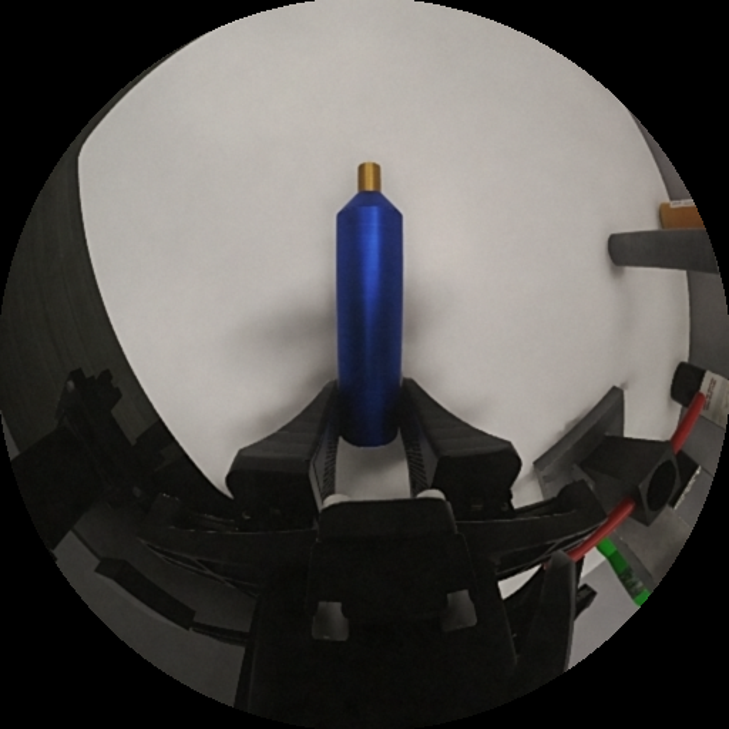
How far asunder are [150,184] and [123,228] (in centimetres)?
3.8

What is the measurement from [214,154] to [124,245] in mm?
92

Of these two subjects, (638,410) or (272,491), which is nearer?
(272,491)

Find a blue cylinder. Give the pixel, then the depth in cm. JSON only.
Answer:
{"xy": [360, 345], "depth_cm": 9.4}

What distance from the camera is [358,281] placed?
8.8 cm

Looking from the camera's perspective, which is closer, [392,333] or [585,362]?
[392,333]

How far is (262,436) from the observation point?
150 millimetres

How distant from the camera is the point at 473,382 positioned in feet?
0.47

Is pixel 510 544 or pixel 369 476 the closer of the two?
pixel 510 544

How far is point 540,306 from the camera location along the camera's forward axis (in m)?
0.13

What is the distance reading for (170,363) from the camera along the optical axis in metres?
0.14

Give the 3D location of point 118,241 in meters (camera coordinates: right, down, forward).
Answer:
(-0.181, -0.091, 0.107)

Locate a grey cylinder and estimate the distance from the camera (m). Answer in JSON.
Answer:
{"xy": [624, 251], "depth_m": 0.102}

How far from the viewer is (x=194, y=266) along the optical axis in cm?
11.9

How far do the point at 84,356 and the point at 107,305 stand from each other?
1666mm

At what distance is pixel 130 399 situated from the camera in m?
0.93

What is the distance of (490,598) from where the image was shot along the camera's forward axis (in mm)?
28

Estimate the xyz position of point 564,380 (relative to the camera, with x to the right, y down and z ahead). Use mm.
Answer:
(149, 12, 147)

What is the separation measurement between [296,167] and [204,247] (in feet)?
0.23
